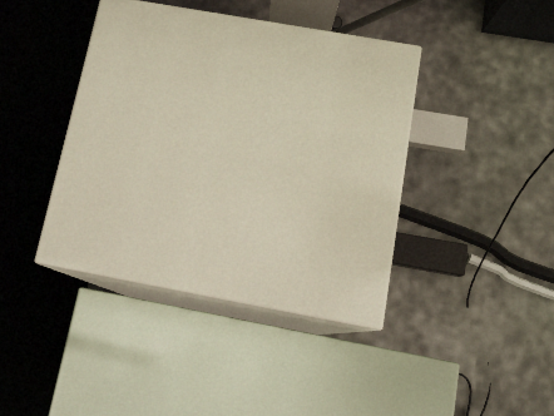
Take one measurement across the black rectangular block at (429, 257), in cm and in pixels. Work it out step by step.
Physical size ≈ 5.8 cm
Opposite edges: (427, 271), (433, 238)
Size in the image = √((433 - 427)² + (271 - 238)²) = 34 px
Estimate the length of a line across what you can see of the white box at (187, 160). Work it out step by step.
Physical size ≈ 31.9 cm
Opposite edges: (63, 140), (400, 195)
Size in the image = √((400 - 63)² + (195 - 140)²) = 341 px
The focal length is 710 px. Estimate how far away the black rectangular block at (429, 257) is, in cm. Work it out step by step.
Depth = focal length · physical size / size in the image = 710 · 5.8 / 34 = 121.1 cm
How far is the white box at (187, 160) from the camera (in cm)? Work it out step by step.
Depth = focal length · physical size / size in the image = 710 · 31.9 / 341 = 66.4 cm
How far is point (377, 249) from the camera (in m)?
0.64
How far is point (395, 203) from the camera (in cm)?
64.9
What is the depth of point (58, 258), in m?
0.65
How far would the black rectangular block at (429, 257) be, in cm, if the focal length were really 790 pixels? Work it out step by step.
Depth = focal length · physical size / size in the image = 790 · 5.8 / 34 = 134.8 cm
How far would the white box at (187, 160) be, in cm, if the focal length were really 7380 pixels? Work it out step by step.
Depth = focal length · physical size / size in the image = 7380 · 31.9 / 341 = 690.4 cm
